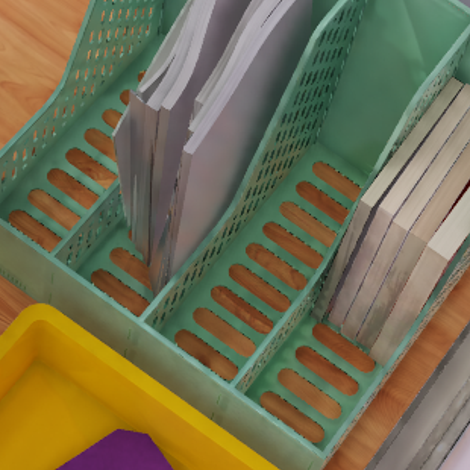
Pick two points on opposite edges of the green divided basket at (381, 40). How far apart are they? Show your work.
True size ≈ 34.1 cm
Edge pixels: (75, 42), (450, 292)
Size in pixels = sqrt((450 - 75)^2 + (292 - 42)^2) = 451 px
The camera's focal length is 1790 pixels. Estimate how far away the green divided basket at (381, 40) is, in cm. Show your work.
Distance = focal length * true size / size in pixels = 1790 * 34.1 / 451 = 135.3 cm
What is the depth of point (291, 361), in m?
1.38
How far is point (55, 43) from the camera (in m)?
1.49
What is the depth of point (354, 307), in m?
1.36
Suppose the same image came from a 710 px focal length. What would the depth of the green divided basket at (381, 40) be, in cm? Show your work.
Distance = focal length * true size / size in pixels = 710 * 34.1 / 451 = 53.7 cm
